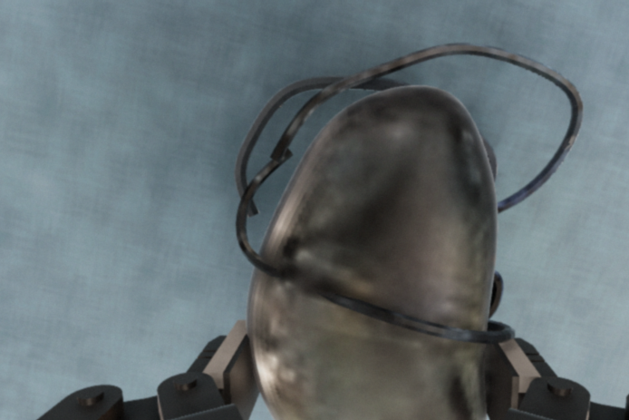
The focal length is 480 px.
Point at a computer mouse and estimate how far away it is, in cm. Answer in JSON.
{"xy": [357, 317], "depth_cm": 11.7}
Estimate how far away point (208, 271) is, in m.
0.200
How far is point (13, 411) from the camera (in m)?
0.212
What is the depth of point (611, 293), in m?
0.200
